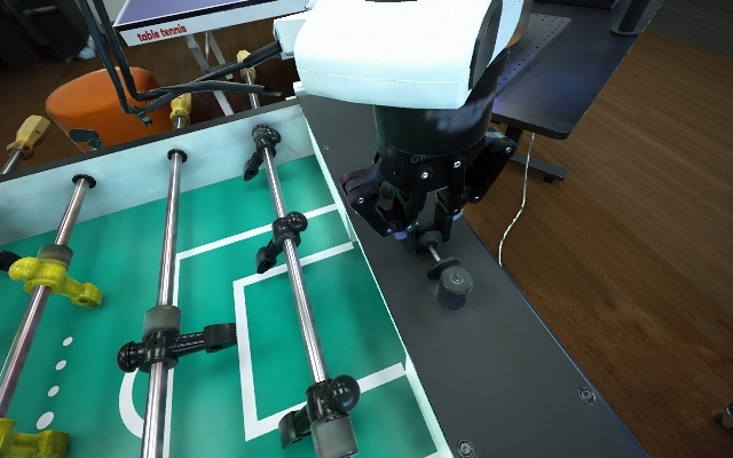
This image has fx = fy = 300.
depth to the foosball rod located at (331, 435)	0.237 m
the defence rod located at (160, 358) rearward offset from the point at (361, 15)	0.187 m
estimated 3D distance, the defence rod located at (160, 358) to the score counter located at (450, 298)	0.279 m
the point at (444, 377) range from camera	0.234 m
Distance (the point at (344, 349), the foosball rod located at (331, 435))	0.132 m
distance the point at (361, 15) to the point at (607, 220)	1.651 m
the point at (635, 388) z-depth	0.949 m
